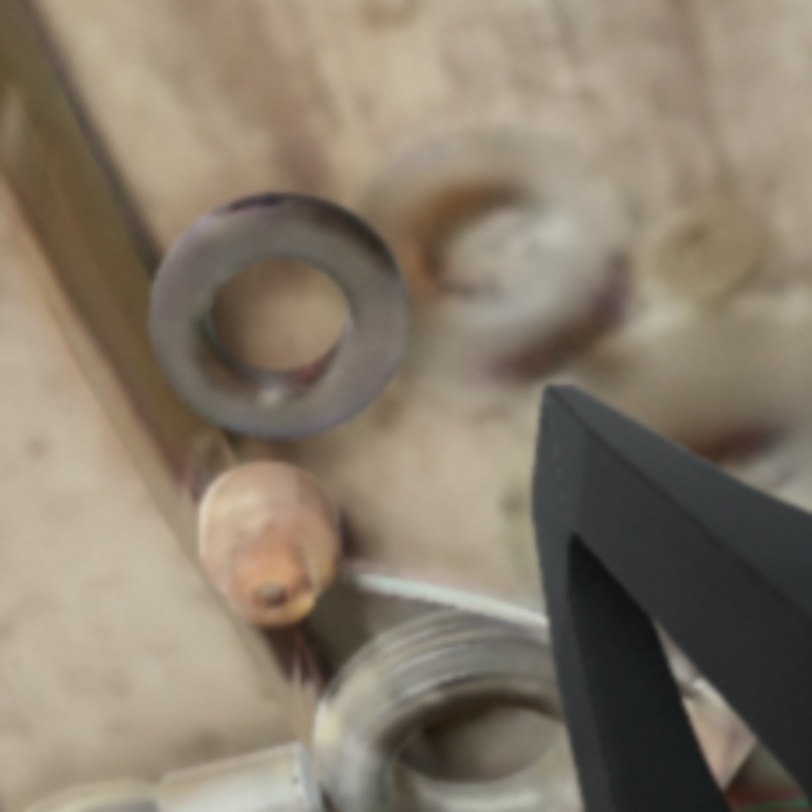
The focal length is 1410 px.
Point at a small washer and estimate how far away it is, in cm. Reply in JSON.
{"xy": [173, 309], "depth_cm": 15.9}
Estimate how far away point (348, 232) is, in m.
0.155
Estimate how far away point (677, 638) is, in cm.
9.3
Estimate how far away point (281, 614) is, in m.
0.166
